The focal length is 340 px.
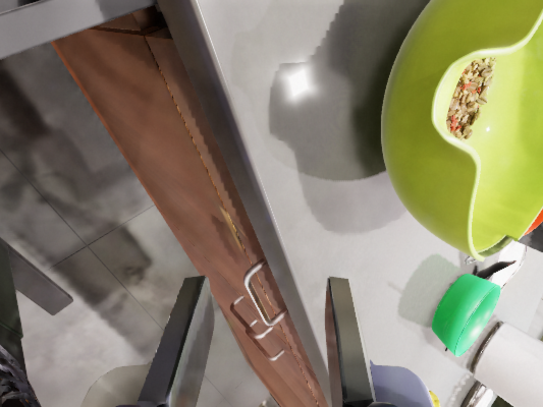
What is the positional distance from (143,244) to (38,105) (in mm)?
517

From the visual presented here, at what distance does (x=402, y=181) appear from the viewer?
0.611ft

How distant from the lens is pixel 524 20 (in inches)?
4.85

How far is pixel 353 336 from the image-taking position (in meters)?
0.08

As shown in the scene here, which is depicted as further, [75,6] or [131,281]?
[131,281]

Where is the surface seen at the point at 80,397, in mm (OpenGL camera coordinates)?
(-693, -709, -1283)

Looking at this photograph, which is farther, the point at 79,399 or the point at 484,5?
the point at 79,399

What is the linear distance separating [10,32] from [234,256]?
38.2 cm

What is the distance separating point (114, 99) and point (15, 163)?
54.2cm

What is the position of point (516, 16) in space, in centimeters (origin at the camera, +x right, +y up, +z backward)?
(9.5, 7.3, -12.6)

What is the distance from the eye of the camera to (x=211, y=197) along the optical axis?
1.312ft

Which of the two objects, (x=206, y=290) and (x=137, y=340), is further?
(x=137, y=340)

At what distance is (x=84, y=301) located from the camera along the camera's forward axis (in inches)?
45.14

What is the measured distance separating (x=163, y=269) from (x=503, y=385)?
3.578 ft

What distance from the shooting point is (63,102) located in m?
0.90

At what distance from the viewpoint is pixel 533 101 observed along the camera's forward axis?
259 millimetres

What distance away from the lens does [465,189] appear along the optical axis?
14.9 centimetres
